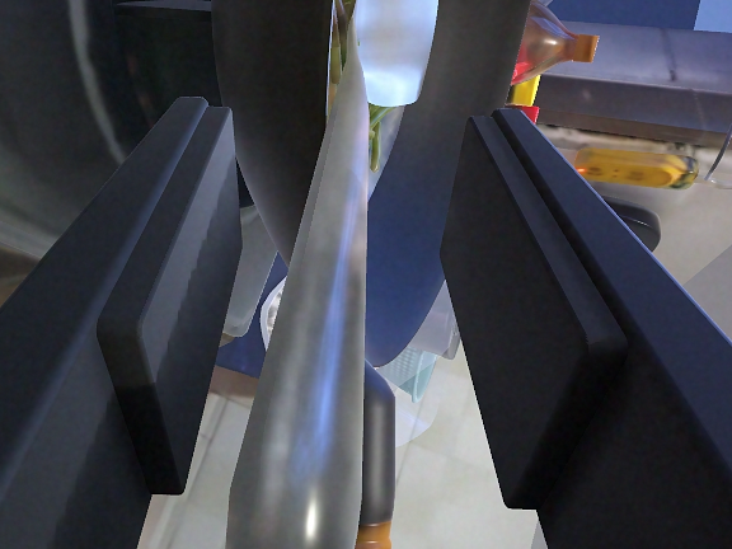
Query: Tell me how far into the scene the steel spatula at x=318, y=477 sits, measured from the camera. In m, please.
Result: 0.03 m
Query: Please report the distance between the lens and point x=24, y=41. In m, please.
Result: 0.18 m
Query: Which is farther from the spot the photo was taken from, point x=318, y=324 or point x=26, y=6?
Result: point x=26, y=6
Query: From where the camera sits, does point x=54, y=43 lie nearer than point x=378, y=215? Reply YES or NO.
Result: YES
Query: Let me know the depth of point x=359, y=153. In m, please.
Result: 0.09 m
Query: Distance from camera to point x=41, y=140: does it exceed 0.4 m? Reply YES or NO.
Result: NO
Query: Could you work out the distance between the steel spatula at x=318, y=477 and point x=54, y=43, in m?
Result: 0.22 m
